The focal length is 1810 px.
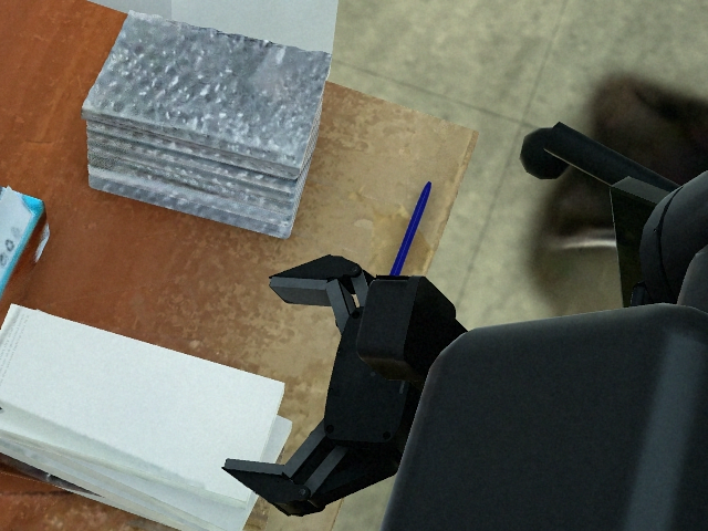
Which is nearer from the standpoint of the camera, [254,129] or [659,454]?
[659,454]

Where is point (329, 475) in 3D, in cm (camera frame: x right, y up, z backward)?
(-1.4, -11.7, -100.5)

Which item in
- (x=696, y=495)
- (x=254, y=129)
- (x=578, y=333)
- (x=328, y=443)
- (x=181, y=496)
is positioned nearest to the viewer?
(x=696, y=495)

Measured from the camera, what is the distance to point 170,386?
1139mm

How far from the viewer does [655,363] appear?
523 millimetres

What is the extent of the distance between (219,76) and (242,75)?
1.6 centimetres

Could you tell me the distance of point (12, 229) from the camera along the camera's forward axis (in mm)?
1204

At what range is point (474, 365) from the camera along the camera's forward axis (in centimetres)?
56.7

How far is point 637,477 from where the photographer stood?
50.5 centimetres

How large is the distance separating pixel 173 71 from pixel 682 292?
0.58 m

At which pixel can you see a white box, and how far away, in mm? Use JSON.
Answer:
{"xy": [221, 408], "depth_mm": 1134}

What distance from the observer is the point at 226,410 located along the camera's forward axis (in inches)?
44.64

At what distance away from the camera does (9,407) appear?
1123 mm

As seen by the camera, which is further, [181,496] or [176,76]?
[176,76]

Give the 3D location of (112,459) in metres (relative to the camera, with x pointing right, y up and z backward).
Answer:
(-0.149, -0.120, -1.113)

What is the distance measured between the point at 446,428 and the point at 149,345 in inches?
24.13

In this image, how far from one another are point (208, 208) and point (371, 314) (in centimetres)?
38.3

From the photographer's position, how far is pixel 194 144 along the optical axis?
1.21 m
